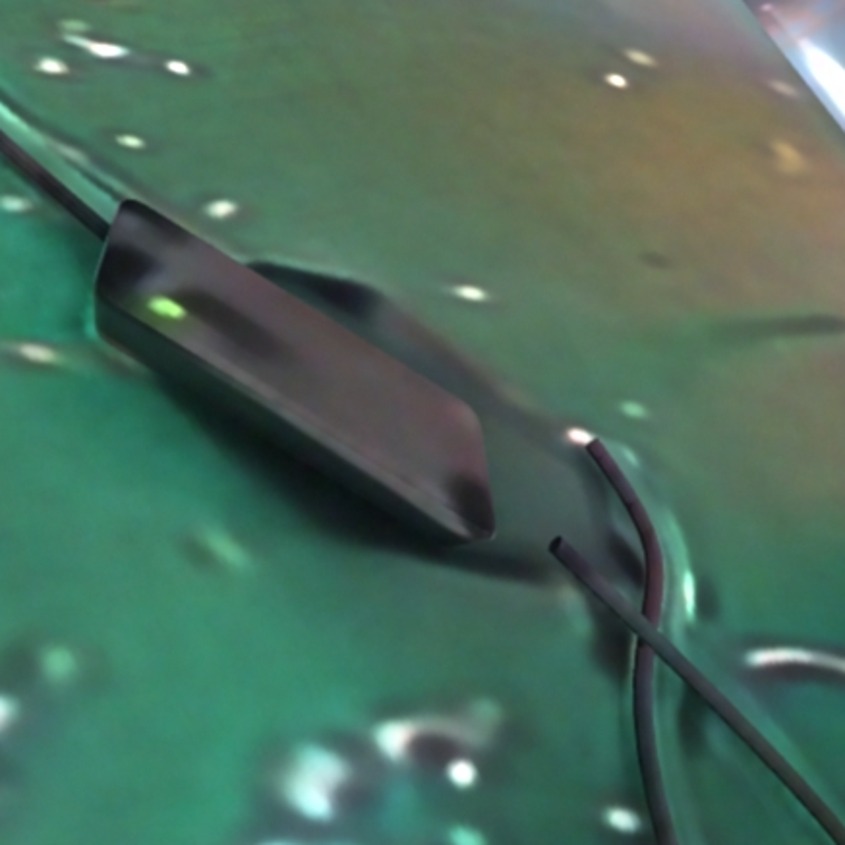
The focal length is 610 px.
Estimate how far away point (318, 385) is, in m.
0.19
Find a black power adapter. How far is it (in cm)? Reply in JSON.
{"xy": [144, 269], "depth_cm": 18.2}
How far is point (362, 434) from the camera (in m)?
0.19
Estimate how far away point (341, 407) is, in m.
0.19
